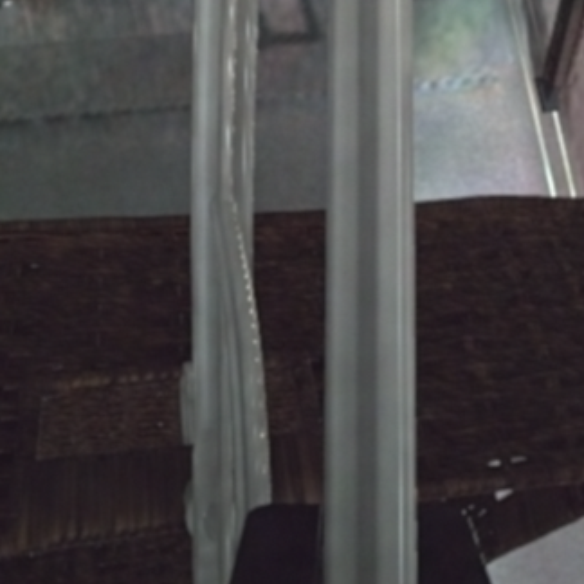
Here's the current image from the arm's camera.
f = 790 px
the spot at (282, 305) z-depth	26.6cm.
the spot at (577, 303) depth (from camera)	28.8cm.
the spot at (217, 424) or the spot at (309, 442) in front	The spot at (217, 424).
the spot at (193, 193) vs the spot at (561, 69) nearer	The spot at (193, 193).
